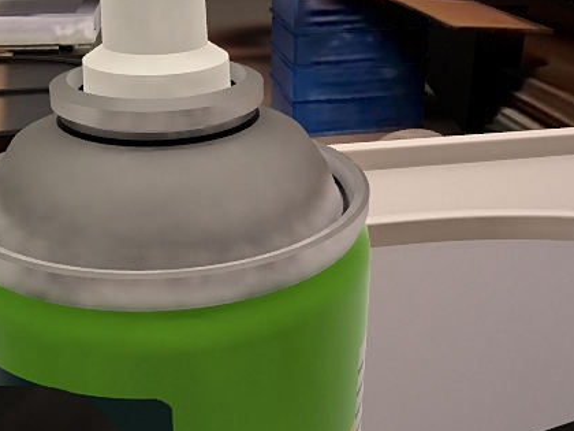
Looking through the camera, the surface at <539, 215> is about 48 cm away.
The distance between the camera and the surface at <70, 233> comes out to 11 cm.
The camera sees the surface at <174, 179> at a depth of 11 cm.
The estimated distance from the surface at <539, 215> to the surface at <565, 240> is 2 cm.
